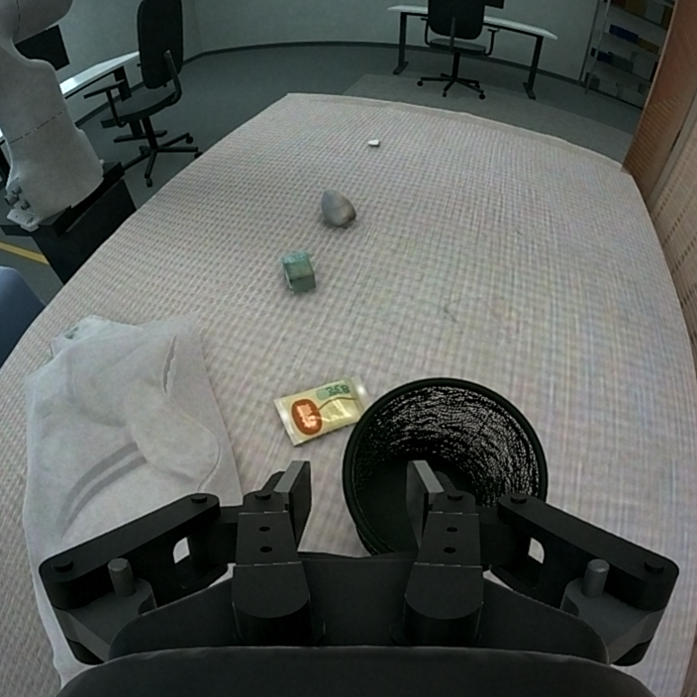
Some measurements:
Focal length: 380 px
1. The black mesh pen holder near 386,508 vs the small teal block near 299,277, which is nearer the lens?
The black mesh pen holder is in front.
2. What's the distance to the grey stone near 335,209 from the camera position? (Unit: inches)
That's 14.8 in.
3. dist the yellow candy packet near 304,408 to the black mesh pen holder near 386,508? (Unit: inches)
Roughly 3.5 in.
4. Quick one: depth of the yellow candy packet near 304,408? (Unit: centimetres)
It's 26.2 cm away.
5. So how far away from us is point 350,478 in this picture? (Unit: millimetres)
147 mm.
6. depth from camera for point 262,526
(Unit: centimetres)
7.6 cm.
